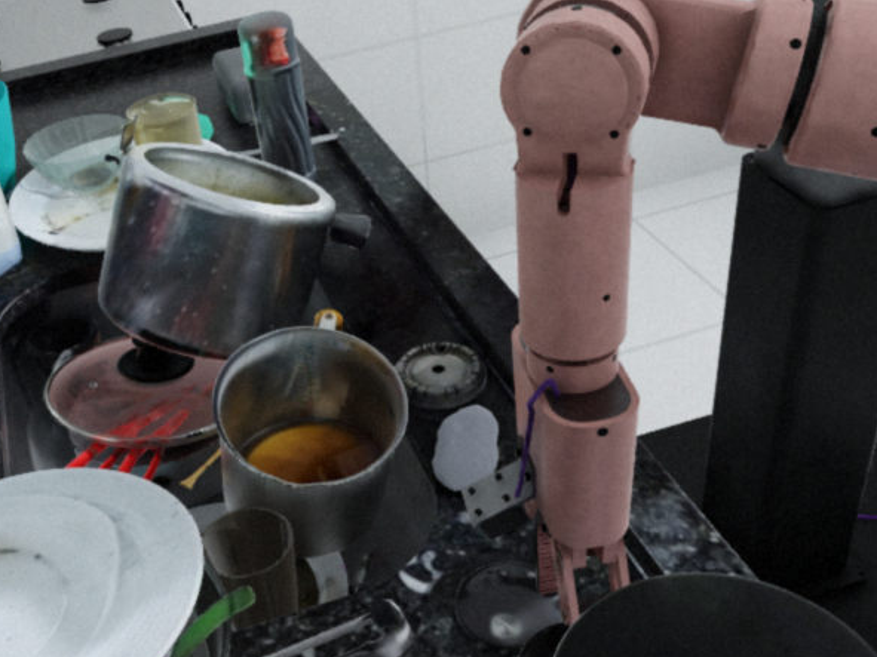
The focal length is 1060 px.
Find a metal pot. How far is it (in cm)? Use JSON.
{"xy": [282, 408], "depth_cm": 92.8}
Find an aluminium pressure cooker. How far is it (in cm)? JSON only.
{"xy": [247, 272], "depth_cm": 91.5}
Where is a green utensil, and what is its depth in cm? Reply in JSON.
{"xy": [226, 605], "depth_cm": 62.3}
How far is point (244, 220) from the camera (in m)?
0.89
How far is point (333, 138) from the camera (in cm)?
121.5
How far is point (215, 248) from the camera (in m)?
0.90
